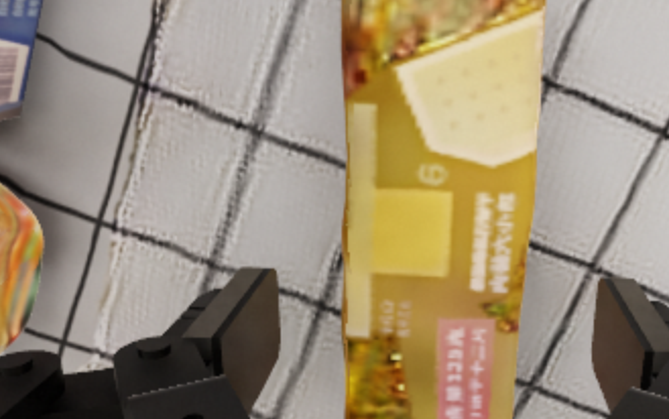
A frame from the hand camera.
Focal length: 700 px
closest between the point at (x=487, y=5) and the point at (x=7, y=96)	the point at (x=487, y=5)
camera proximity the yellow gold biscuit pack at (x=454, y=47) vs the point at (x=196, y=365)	the point at (x=196, y=365)
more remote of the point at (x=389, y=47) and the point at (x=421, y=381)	the point at (x=421, y=381)
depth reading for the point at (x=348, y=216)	17 cm
